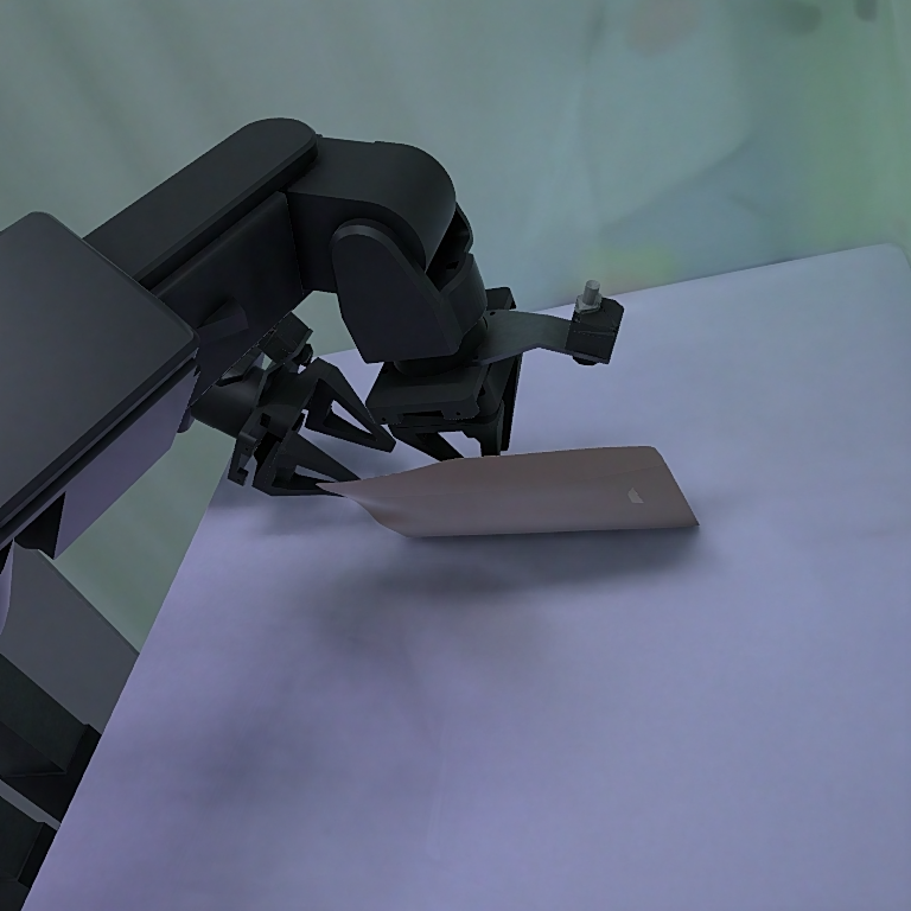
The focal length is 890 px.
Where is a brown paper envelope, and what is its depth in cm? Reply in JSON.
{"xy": [529, 488], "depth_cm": 52.7}
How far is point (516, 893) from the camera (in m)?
0.456
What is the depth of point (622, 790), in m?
0.476
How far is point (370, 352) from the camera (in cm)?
47.6
